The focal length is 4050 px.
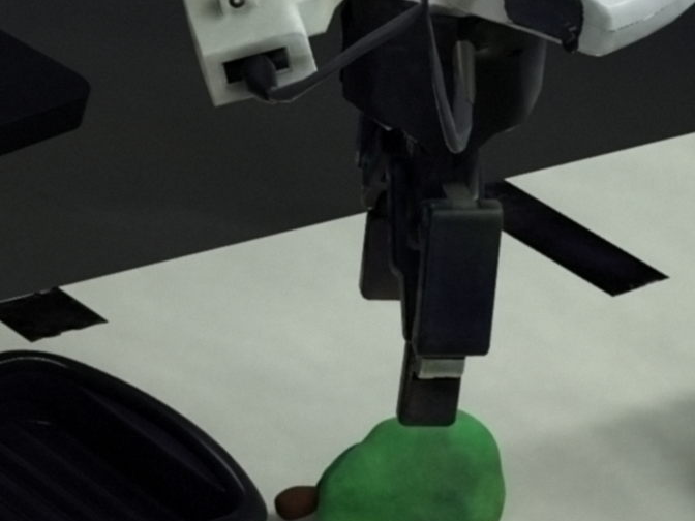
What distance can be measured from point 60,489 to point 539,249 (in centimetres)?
41.4

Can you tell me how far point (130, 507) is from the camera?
1.692 meters

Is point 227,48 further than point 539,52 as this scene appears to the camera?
No

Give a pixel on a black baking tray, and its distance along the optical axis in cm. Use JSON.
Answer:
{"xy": [46, 512], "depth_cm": 167.1}

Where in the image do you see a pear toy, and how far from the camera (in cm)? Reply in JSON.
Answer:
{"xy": [398, 465], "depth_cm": 169.6}

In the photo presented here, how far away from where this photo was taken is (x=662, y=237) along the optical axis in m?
2.081

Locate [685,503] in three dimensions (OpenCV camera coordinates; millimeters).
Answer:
(153, 110, 1830)

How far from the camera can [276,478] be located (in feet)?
5.752

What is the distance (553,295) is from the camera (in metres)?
1.987

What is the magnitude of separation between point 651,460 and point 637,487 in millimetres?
30

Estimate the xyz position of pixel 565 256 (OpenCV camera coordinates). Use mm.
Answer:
(109, -2, 2029)

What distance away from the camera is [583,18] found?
1394 millimetres

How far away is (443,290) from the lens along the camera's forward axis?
144.2 cm

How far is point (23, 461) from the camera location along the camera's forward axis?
5.588 ft

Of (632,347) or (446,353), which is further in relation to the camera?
(632,347)

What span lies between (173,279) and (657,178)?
356 mm

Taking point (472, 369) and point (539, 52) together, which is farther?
point (472, 369)

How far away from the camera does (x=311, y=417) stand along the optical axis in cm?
181.1

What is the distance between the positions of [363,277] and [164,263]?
1.145ft
